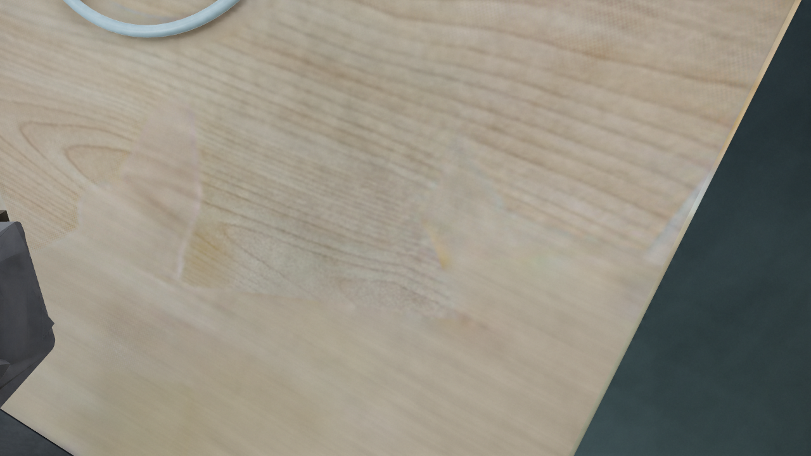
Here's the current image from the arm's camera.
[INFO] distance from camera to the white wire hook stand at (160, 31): 11.9 in
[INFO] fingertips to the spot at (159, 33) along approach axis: 9.6 in
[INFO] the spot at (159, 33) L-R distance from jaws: Left by 4.7 in
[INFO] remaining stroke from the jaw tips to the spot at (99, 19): 10.0 in
